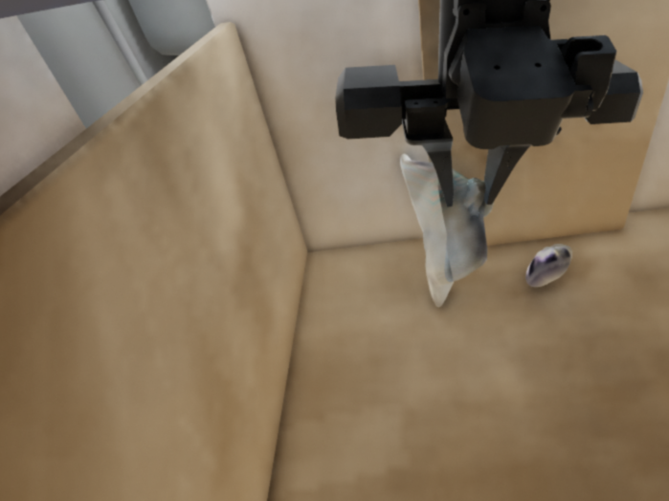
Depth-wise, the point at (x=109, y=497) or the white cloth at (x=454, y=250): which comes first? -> The point at (x=109, y=497).
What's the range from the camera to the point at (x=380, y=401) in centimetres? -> 30.4 cm.
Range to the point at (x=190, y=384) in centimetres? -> 20.2 cm.
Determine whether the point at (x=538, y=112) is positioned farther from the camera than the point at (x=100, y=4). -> Nope.
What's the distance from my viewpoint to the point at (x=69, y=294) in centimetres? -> 14.2 cm.
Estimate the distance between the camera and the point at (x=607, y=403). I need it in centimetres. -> 26.0 cm.
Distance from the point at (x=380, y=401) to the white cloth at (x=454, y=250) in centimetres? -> 12.4 cm.
